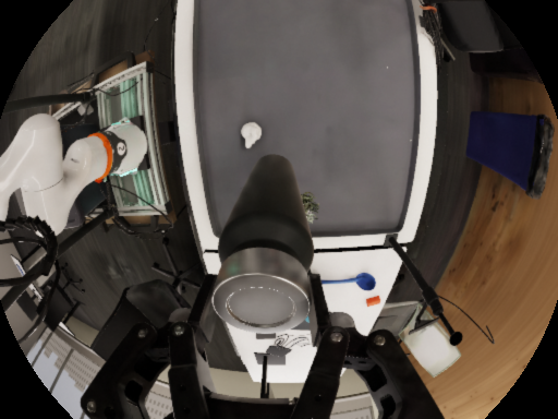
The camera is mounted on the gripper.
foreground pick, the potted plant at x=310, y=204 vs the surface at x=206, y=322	The surface at x=206, y=322
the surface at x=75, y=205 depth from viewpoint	0.39 metres
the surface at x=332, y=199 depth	0.56 metres
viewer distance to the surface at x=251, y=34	0.37 metres
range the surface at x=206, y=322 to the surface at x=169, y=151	1.45 metres
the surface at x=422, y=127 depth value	0.46 metres
